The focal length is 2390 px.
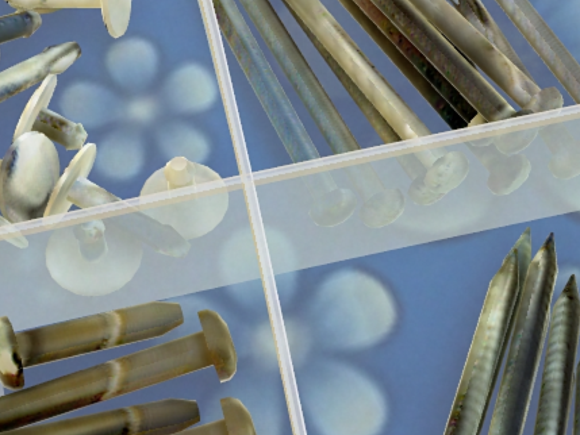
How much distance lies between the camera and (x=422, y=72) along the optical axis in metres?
0.344

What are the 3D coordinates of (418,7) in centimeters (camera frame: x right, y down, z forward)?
(1.9, -3.1, 35.2)

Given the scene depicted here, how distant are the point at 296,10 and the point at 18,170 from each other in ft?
0.159

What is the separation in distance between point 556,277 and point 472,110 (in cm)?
2.7

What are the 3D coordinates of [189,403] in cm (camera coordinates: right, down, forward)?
(-1.4, 2.5, 32.5)

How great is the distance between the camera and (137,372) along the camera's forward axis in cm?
32.5

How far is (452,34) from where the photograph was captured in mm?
347

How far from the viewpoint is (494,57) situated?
1.127 ft

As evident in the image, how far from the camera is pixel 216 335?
0.323 m

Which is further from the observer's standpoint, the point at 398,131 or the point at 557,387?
the point at 398,131

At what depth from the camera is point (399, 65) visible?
1.153 feet

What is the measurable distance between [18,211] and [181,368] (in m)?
0.034

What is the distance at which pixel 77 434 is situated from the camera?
32.1cm

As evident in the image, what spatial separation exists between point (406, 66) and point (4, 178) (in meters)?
0.062

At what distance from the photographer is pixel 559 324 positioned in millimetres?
325

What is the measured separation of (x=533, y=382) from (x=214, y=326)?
0.044m

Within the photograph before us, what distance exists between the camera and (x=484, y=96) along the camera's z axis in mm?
332

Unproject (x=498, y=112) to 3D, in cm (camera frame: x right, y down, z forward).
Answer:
(2.9, -1.4, 33.0)

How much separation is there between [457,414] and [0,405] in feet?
0.205
